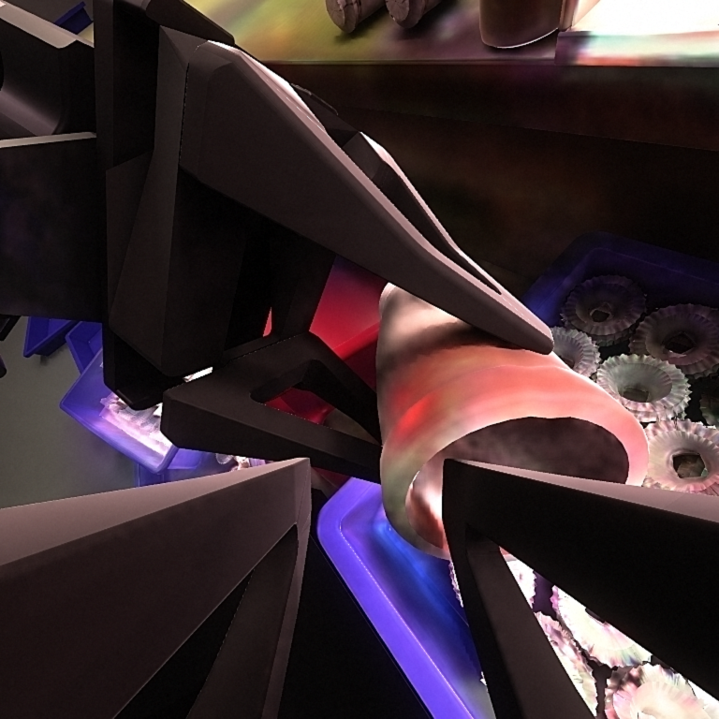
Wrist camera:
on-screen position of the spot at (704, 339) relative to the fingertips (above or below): above
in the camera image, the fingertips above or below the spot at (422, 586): above
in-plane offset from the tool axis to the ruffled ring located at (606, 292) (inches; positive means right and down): (+10, -2)
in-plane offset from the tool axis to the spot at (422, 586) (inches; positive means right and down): (+2, +8)
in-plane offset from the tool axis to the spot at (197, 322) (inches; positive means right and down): (-2, -1)
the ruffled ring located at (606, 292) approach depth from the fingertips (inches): 10
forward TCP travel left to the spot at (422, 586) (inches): 8
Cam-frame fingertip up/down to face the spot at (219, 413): up
